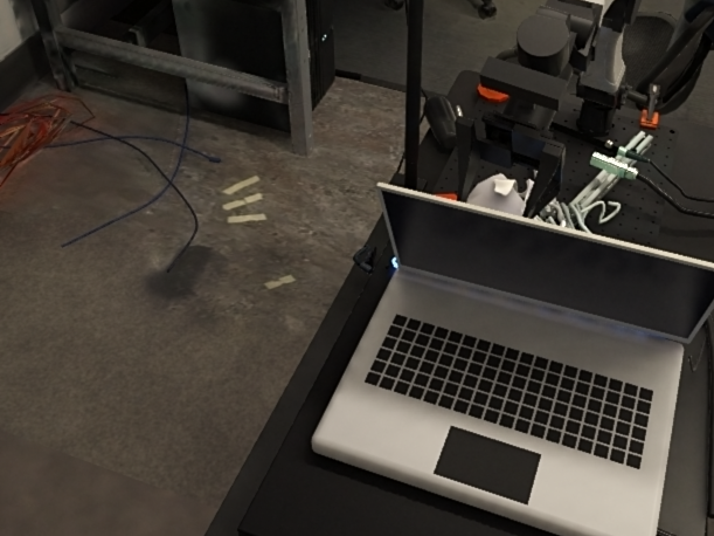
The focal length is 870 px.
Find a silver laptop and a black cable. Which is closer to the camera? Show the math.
Silver laptop: pixel (444, 382), depth ≈ 106.3 cm
Black cable: pixel (711, 215), depth ≈ 142.5 cm
Depths: 106.3 < 142.5
Closer: silver laptop
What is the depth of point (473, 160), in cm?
101.0
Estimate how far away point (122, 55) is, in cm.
262.5
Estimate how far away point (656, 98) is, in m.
1.65
